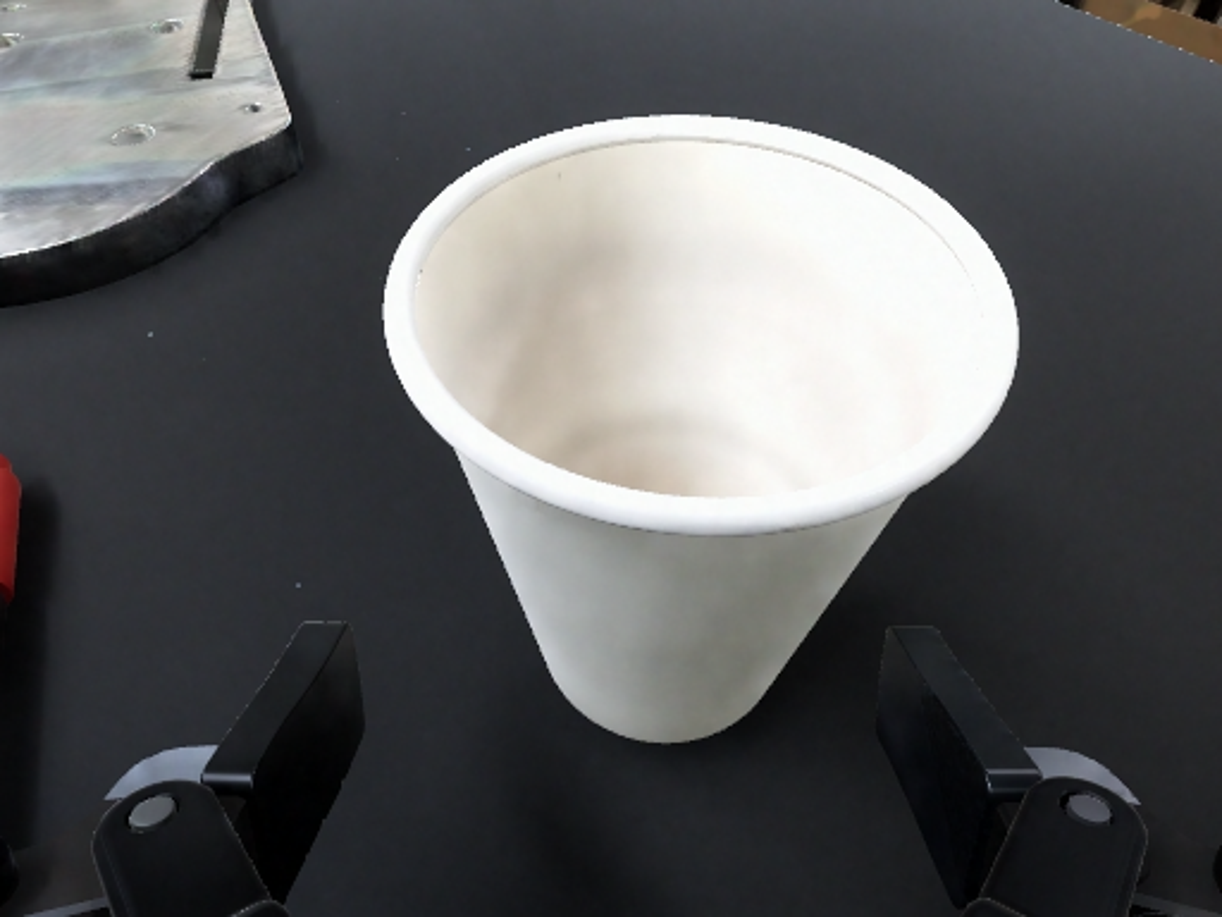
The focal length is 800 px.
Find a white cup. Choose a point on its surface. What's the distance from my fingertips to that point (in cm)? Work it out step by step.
Where the fingertips would meet: pixel (618, 632), depth ≈ 14.4 cm
White cup: pixel (626, 366), depth ≈ 17.7 cm
Forward = object depth - fingertip depth = 17.7 - 14.4 = 3.3 cm
Right of the fingertips ≈ 0.2 cm
Down from the fingertips ≈ -5.2 cm
Total distance = sqrt(forward^2 + right^2 + down^2) = sqrt(3.3^2 + 0.2^2 + (-5.2)^2) = 6.2 cm
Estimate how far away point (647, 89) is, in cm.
37.5
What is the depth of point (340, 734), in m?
0.122
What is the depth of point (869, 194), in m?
0.135
